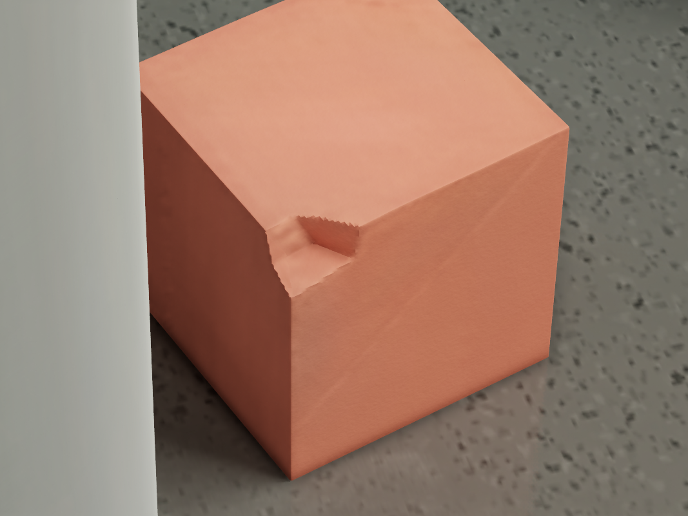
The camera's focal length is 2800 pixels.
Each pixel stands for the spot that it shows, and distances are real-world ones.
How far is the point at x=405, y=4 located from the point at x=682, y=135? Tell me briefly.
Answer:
Somewhere around 8.9 centimetres.
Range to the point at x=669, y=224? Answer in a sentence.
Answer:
I'd say 56.2 centimetres.
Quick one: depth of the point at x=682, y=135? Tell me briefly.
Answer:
58.1 centimetres, roughly.
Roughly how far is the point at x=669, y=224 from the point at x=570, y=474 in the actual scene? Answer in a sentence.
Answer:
That's roughly 6.9 centimetres.
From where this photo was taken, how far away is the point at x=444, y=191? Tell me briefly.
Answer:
Roughly 48.4 centimetres from the viewpoint.
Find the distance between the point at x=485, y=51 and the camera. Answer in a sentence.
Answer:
The camera is 50.8 centimetres from the point at x=485, y=51.
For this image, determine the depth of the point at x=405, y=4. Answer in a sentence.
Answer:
The camera is 51.8 centimetres from the point at x=405, y=4.
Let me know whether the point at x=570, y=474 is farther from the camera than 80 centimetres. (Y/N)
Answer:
N.
